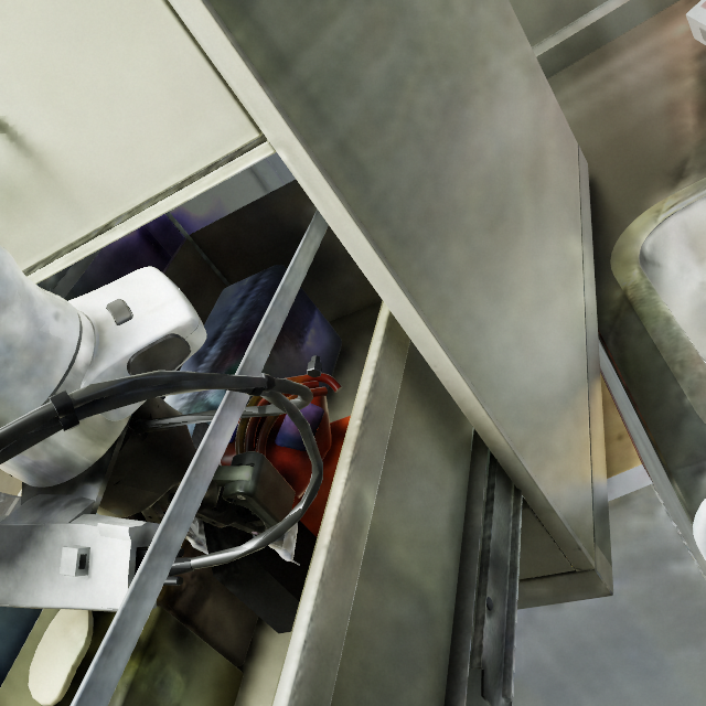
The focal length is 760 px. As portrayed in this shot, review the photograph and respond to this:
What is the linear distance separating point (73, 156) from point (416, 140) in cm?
23.3

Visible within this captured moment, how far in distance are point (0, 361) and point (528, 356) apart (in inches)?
15.60

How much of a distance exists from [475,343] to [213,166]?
0.208m

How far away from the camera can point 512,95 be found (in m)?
0.837

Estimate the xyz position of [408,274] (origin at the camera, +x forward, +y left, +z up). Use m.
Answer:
(0.456, -0.033, 0.047)

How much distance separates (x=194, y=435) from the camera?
0.563 m

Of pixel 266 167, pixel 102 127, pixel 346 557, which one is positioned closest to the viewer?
pixel 346 557

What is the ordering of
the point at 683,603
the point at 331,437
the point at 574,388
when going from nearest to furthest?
the point at 331,437 → the point at 574,388 → the point at 683,603

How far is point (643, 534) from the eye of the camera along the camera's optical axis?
2.493ft

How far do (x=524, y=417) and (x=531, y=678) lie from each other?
0.493 metres

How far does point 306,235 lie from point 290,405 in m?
0.180

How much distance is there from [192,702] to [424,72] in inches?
19.35

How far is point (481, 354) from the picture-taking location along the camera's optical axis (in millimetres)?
517

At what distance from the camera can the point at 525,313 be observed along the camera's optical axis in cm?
63.1

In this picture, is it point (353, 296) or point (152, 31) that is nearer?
point (152, 31)

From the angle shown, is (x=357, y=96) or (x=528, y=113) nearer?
(x=357, y=96)

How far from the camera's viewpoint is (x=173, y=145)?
0.407 m

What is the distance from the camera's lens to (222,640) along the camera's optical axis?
0.560 m

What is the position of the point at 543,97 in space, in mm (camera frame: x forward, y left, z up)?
(983, -245, 328)

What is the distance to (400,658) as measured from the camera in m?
0.381

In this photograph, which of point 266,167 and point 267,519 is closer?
point 267,519

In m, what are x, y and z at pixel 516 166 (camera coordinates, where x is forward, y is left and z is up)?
(0.757, -0.162, 0.185)

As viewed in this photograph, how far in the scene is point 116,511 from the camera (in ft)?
1.399
